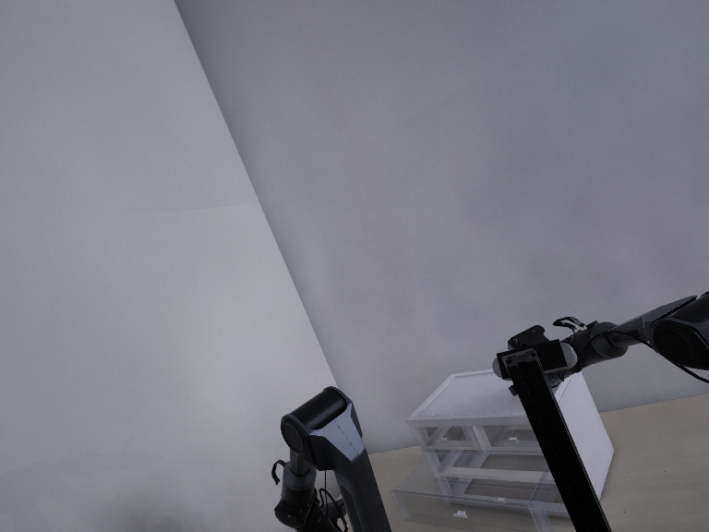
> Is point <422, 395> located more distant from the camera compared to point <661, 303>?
yes
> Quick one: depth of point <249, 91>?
1.413 meters
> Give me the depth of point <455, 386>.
1.127 meters
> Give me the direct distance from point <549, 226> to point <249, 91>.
1.032 meters
